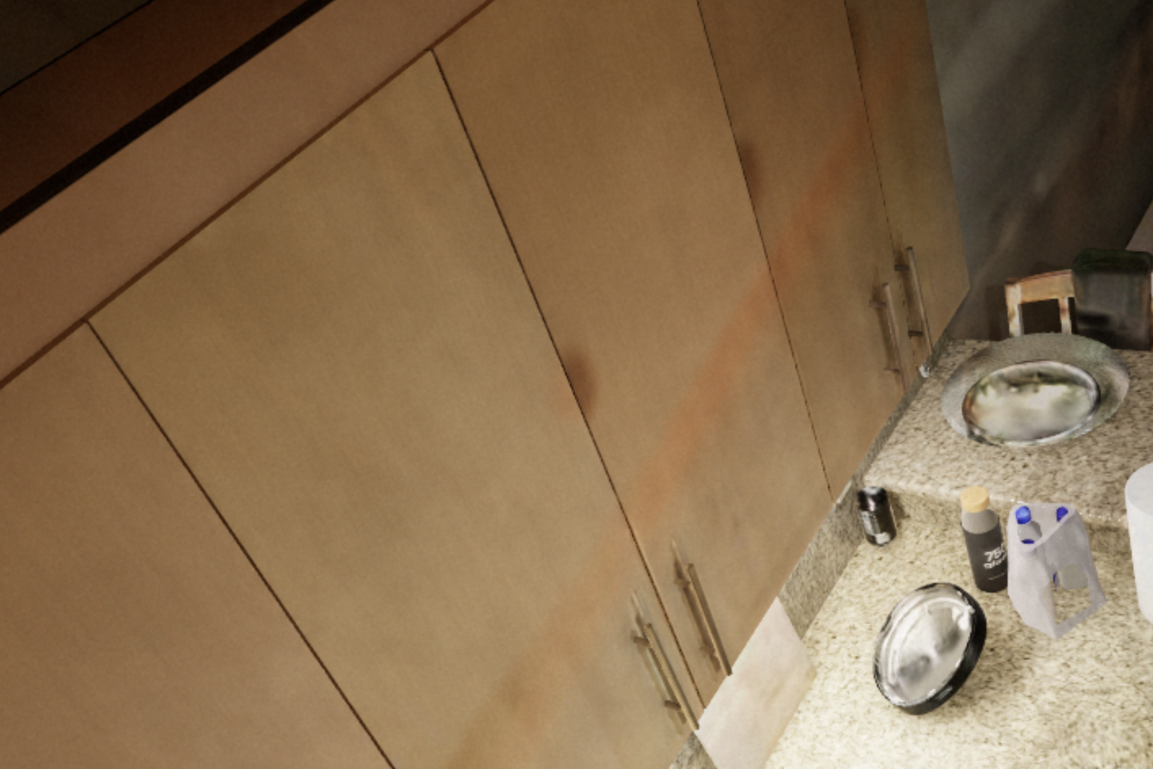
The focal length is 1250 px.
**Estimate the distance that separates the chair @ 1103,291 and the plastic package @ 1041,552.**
about 77 cm

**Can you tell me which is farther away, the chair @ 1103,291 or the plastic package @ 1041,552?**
the chair

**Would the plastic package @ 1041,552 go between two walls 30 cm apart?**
yep

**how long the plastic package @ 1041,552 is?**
about 24 cm

